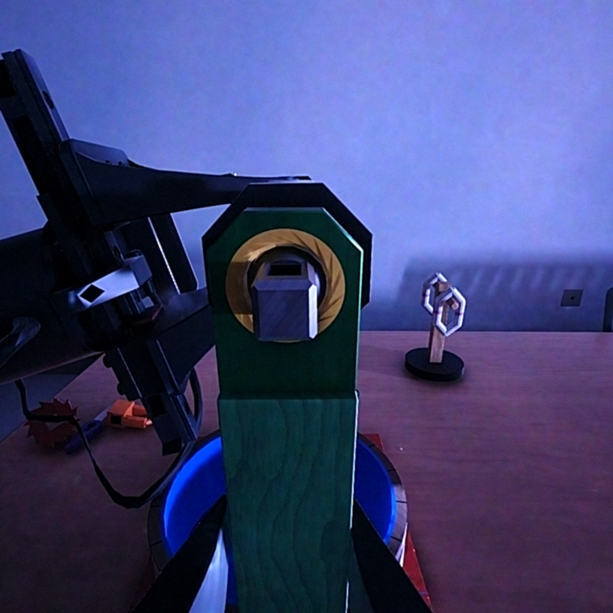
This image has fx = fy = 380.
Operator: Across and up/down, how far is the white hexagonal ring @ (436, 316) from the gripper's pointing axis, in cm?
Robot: To center the white hexagonal ring @ (436, 316) on the tool axis, the gripper moves 12.9 cm to the right and 3.9 cm down.
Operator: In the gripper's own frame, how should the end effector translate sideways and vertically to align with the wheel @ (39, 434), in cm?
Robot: To line the gripper up with the wheel @ (39, 434) in its own frame, it should move 19.6 cm to the left and 9.9 cm down.
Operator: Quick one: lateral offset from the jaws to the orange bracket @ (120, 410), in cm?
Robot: Relative to the jaws, the side-to-side position of the orange bracket @ (120, 410) is 14.9 cm to the left.
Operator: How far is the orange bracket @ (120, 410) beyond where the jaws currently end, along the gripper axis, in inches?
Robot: The axial distance from the jaws to the orange bracket @ (120, 410) is 7.8 in.
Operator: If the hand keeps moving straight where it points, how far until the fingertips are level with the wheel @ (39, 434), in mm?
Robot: The remaining forward travel before the fingers are even with the wheel @ (39, 434) is 169 mm.
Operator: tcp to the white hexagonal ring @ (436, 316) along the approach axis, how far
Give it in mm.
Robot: Along the gripper's pointing direction, the white hexagonal ring @ (436, 316) lies ahead of the fingertips by 259 mm.
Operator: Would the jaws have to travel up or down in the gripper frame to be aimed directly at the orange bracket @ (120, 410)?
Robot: For pointing at the orange bracket @ (120, 410), the required vertical shift in the tool frame is down.
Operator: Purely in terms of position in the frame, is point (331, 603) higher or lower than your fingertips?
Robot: Point (331, 603) is lower in the frame.
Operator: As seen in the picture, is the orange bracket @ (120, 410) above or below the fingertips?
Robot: The orange bracket @ (120, 410) appears above the fingertips in the picture.
